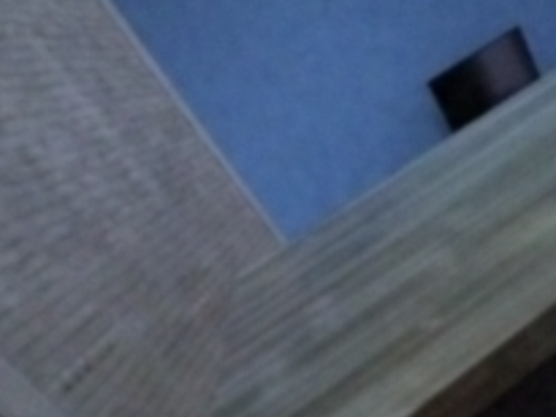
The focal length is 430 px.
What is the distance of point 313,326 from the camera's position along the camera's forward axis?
20.1cm

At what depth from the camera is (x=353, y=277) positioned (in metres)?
0.223

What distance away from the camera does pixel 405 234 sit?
0.233 meters

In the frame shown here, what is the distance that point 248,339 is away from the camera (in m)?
0.239

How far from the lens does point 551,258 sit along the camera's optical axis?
4.87 inches

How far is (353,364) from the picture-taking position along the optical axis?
0.488 feet

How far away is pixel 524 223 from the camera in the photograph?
0.156 m

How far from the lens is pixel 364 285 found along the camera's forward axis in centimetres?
20.5

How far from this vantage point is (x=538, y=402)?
0.606ft

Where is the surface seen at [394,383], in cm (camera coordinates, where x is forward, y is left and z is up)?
(12.4, -3.8, -5.6)

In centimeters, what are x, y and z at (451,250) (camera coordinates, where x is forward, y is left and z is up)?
(17.8, -8.1, -2.0)

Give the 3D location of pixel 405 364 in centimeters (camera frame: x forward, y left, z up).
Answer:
(12.8, -4.3, -5.2)
